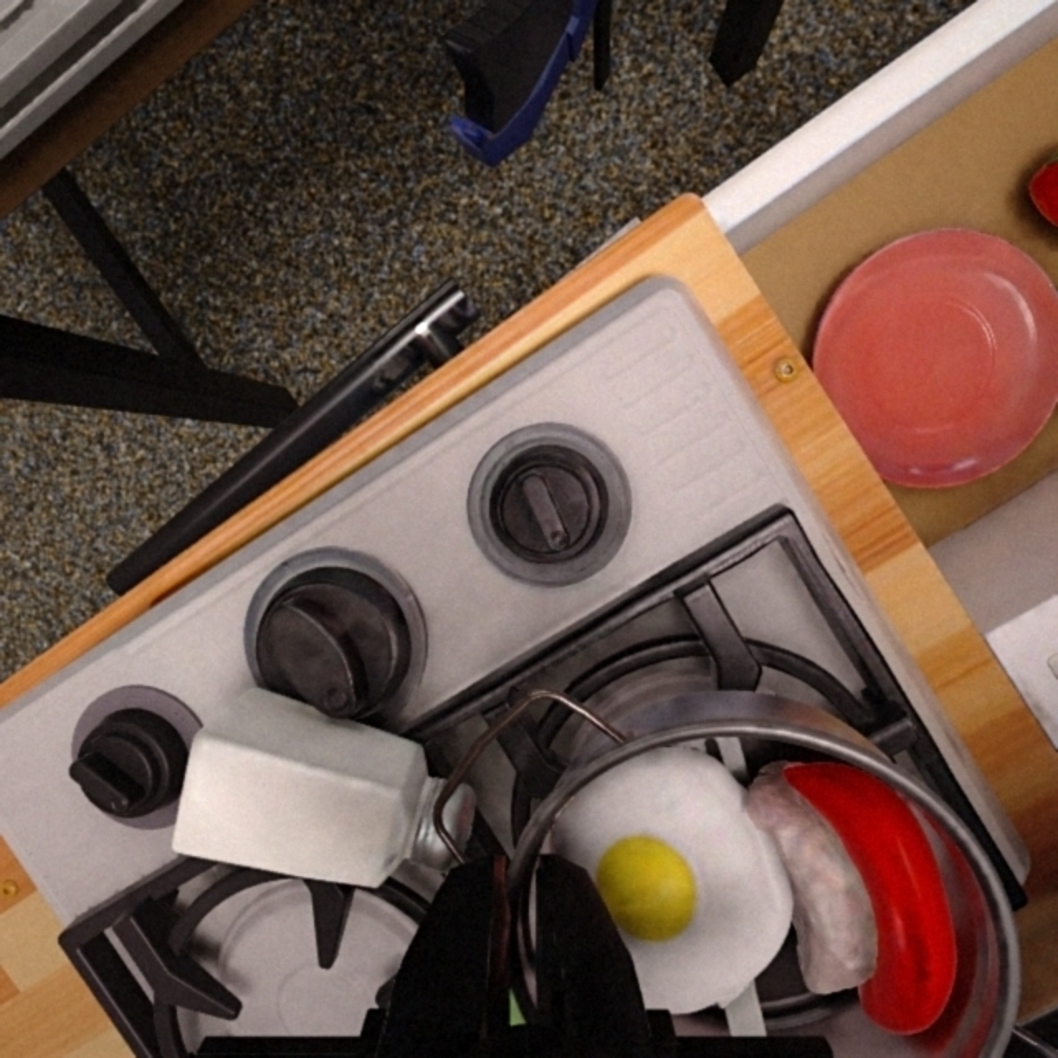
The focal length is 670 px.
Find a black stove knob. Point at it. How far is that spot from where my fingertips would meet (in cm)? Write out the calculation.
Where the fingertips would meet: at (520, 910), depth: about 14.2 cm
Black stove knob: at (351, 617), depth: about 20.1 cm
Ahead = object depth - fingertip depth = 20.1 - 14.2 = 5.9 cm
Right of the fingertips: about -5.1 cm
Down from the fingertips: about -5.4 cm
Straight-line distance = sqrt(ahead^2 + right^2 + down^2) = sqrt(5.9^2 + (-5.1)^2 + (-5.4)^2) = 9.5 cm
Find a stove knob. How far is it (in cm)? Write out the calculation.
Pixel: (124, 777)
Opposite edges: (95, 727), (171, 804)
Span in the image = sqrt((171 - 95)^2 + (804 - 727)^2) = 108 px
True span: about 3.5 cm
Depth = focal length * true span / span in the image = 670 * 3.5 / 108 = 21.7 cm
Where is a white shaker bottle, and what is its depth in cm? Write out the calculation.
Pixel: (341, 815)
Opposite edges: (188, 764), (421, 811)
Span in the image = sqrt((421 - 188)^2 + (811 - 764)^2) = 238 px
True span: about 6.1 cm
Depth = focal length * true span / span in the image = 670 * 6.1 / 238 = 17.2 cm
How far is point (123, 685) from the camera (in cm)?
22.3
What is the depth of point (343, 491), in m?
0.210
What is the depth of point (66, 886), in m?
0.234
